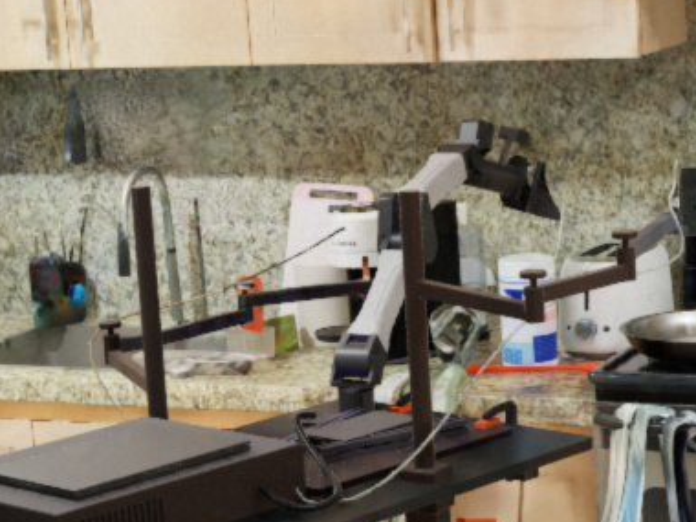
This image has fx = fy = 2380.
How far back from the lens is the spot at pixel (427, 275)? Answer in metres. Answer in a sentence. The distance between the lens and the spot at pixel (427, 275) is 4.73 m.
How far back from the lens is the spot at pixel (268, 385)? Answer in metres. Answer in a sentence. The distance between the lens and the spot at pixel (268, 385) is 4.56 m.
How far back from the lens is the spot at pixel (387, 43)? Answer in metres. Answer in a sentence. The distance between the lens and the spot at pixel (387, 43) is 4.64 m.
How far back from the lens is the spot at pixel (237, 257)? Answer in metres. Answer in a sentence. The distance between the lens and the spot at pixel (237, 257) is 5.22 m.
